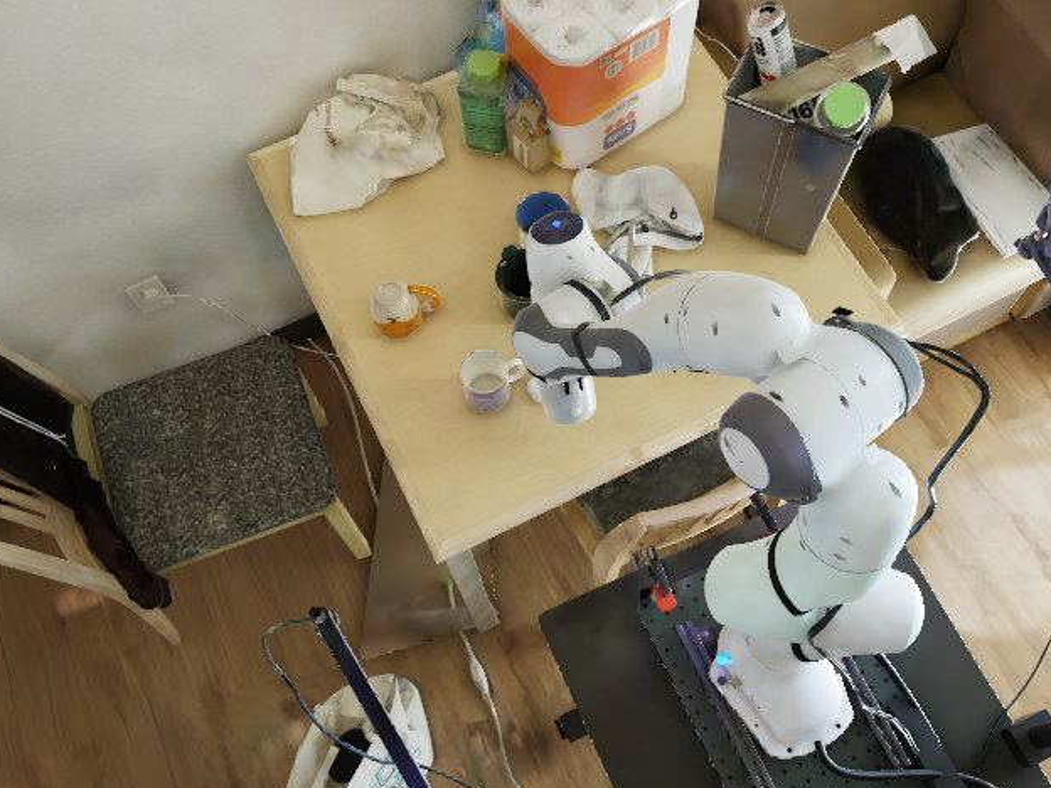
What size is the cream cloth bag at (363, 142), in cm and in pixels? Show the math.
Actual size ≈ 27.7 cm
Opposite edges: (293, 148), (439, 136)
Size in the image = sqrt((439 - 293)^2 + (148 - 136)^2) = 146 px
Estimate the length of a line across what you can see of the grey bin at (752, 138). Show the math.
Actual size ≈ 20.9 cm
Opposite edges: (724, 110), (847, 168)
Size in the image = sqrt((847 - 724)^2 + (168 - 110)^2) = 136 px
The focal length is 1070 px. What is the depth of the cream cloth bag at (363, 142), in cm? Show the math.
Distance = focal length * actual size / size in the image = 1070 * 27.7 / 146 = 203.0 cm
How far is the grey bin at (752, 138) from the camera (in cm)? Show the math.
Distance = focal length * actual size / size in the image = 1070 * 20.9 / 136 = 164.4 cm
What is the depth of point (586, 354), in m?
1.23
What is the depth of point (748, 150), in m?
1.72
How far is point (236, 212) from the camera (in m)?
2.21
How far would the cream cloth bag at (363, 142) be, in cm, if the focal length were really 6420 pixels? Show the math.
Distance = focal length * actual size / size in the image = 6420 * 27.7 / 146 = 1218.0 cm
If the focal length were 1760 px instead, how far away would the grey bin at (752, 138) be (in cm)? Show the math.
Distance = focal length * actual size / size in the image = 1760 * 20.9 / 136 = 270.5 cm
